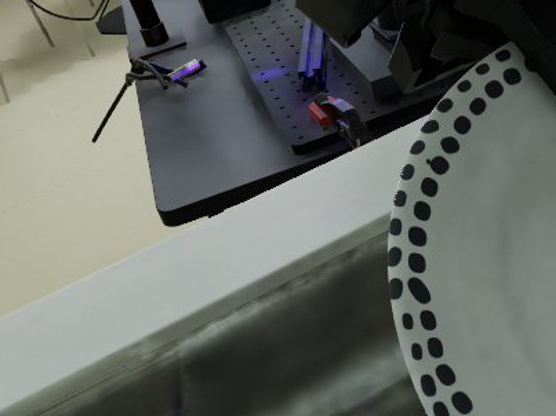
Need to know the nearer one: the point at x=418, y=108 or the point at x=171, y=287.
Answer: the point at x=171, y=287
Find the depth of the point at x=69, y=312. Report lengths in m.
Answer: around 0.550 m
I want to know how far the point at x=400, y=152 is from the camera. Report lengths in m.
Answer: around 0.609 m
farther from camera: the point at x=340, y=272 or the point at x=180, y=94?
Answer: the point at x=180, y=94
